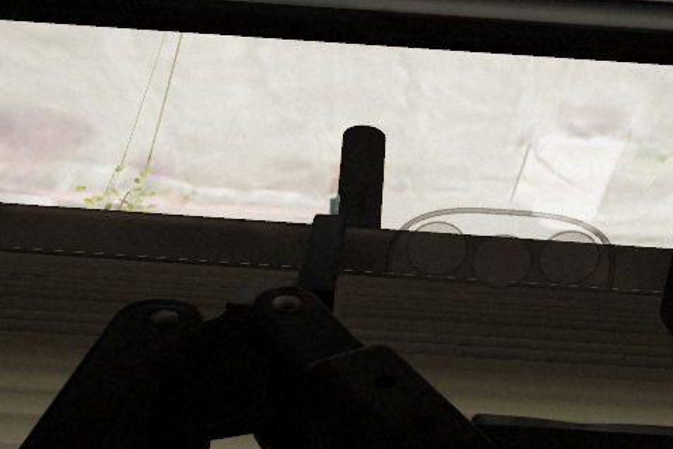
Need to know: does aligning with the spot at (220,235) require a leftward move of the jaws? Return a boolean.
True
How far away along the pointing direction is the spot at (280,242) from the gripper fingertips? In centimetres, please. Tell me briefly.
Close to 0.6 centimeters.
How far should I advance the hand so its fingertips are level with the spot at (133,223)? In centimetres, please. Tell me briefly.
Looks like 0.7 centimeters.
How far do I shift left or right to line up with the spot at (280,242)? In centimetres, please. Tell me briefly.
Best guess: 5.3 centimeters left.
The spot at (220,235) is how far from the camera? In centimetres, please. Tell me briefly.
Close to 18.0 centimeters.
Figure out whether the spot at (133,223) lies left or right of the hand. Tell me briefly.
My answer: left.
